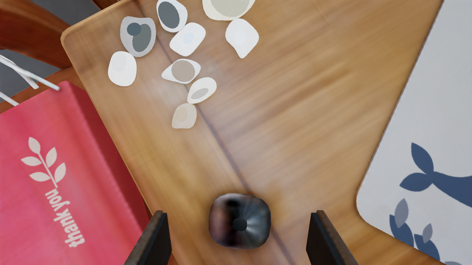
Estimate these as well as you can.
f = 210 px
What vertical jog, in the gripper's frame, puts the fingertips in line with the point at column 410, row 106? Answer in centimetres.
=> 5.5 centimetres up
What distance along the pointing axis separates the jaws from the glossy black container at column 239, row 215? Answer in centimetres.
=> 3.4 centimetres
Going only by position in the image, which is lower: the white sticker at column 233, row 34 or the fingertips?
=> the fingertips
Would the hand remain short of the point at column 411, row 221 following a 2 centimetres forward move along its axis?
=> yes
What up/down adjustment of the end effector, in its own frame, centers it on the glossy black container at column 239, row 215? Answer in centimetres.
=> 1.9 centimetres down
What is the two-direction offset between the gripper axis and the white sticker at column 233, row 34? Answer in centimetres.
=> 0.4 centimetres left and 11.7 centimetres up
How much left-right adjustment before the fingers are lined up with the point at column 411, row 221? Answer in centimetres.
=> 14.7 centimetres right
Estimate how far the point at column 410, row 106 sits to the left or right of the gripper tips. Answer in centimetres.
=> 15.5 centimetres right
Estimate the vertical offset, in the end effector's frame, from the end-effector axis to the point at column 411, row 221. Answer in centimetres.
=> 3.5 centimetres down
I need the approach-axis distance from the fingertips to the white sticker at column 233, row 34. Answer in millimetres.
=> 122 millimetres
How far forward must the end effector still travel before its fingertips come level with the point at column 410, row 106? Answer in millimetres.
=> 90 millimetres
